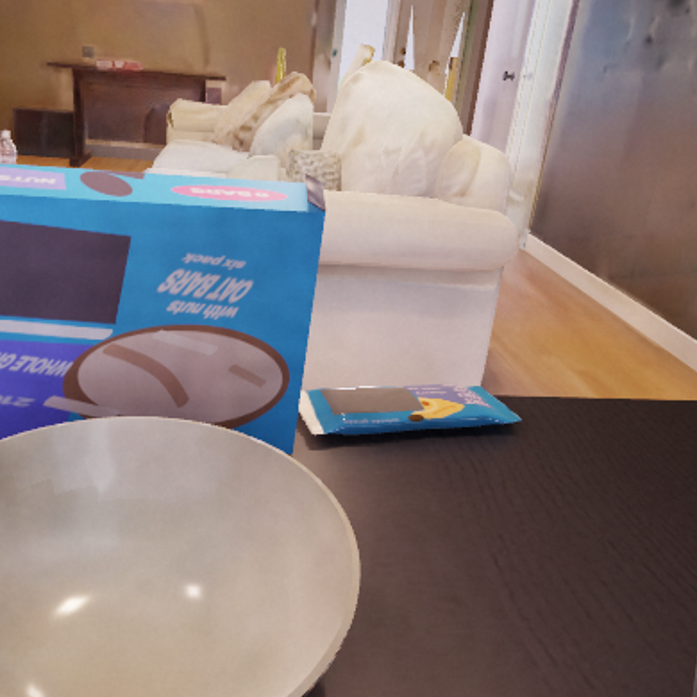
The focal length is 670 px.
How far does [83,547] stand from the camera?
276 millimetres

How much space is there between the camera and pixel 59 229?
30.6 cm

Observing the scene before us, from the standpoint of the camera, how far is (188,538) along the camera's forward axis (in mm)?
285

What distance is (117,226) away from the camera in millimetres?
310

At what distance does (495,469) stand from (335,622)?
0.686 feet

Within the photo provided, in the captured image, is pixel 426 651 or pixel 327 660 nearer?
pixel 327 660

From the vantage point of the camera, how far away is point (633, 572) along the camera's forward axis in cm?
33.0

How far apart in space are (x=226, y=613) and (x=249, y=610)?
10mm

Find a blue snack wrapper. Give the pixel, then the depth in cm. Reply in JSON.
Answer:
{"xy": [458, 410], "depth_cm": 42.8}

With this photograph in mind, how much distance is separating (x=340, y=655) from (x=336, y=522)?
2.23 inches

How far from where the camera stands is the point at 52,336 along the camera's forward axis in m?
0.328

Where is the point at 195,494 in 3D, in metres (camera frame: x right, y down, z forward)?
(-0.067, 0.064, 0.291)

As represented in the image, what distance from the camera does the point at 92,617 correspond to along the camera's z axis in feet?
0.848

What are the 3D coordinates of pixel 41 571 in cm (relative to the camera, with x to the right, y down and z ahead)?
(-12.2, 8.8, 26.3)

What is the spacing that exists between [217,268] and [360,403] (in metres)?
0.135

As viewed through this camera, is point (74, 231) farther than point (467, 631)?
Yes

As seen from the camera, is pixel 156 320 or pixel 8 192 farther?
pixel 156 320

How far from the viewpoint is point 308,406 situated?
421 mm
